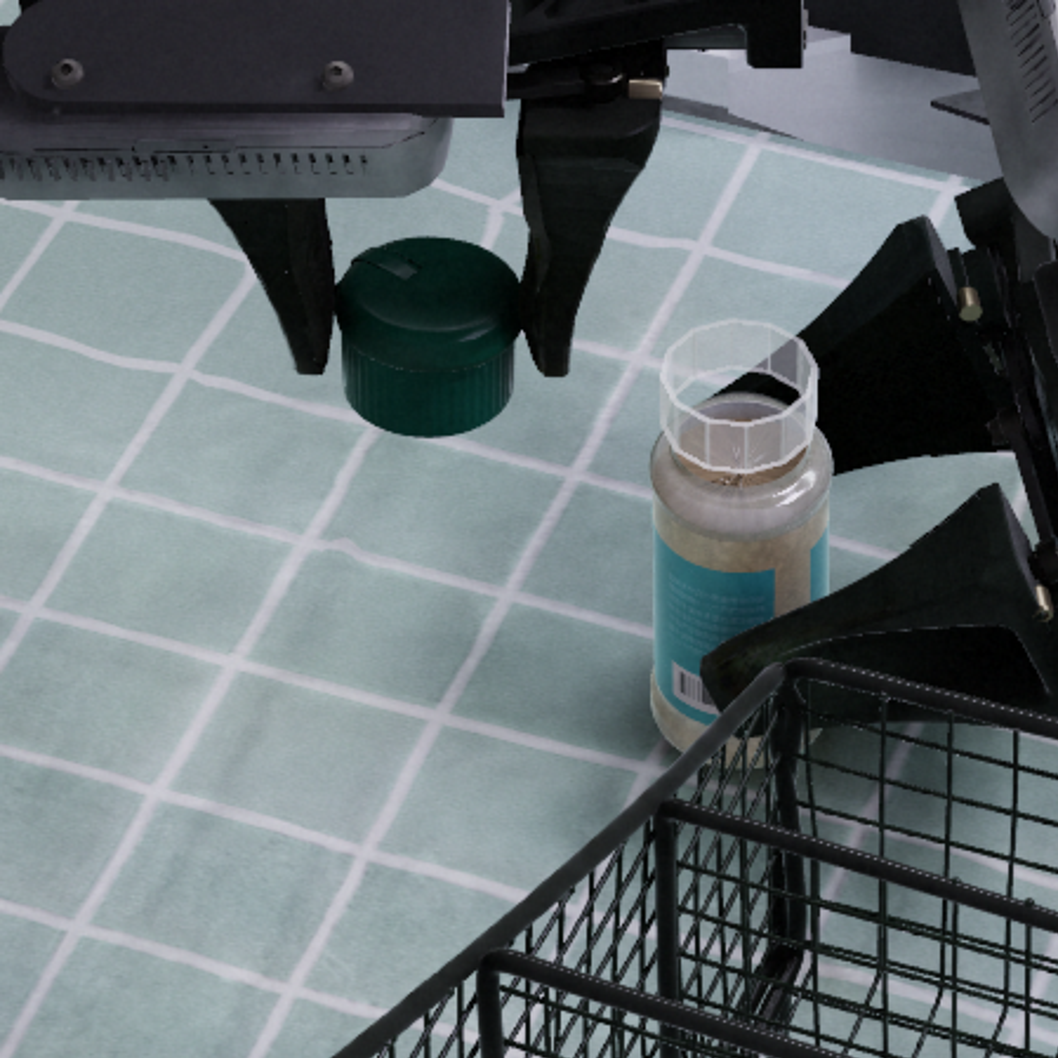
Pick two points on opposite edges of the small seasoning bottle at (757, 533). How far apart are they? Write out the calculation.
True size ≈ 3.6 cm
Edges: (652, 535), (828, 533)
Size in the image = √((828 - 652)² + (535 - 533)²) = 176 px
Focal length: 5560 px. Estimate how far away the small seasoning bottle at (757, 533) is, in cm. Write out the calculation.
Depth = focal length × true size / size in the image = 5560 × 3.6 / 176 = 113.7 cm
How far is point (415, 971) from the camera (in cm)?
112.1
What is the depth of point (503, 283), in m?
1.065
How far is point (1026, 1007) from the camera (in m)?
0.948
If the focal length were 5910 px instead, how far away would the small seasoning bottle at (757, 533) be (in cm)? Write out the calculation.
Depth = focal length × true size / size in the image = 5910 × 3.6 / 176 = 120.9 cm
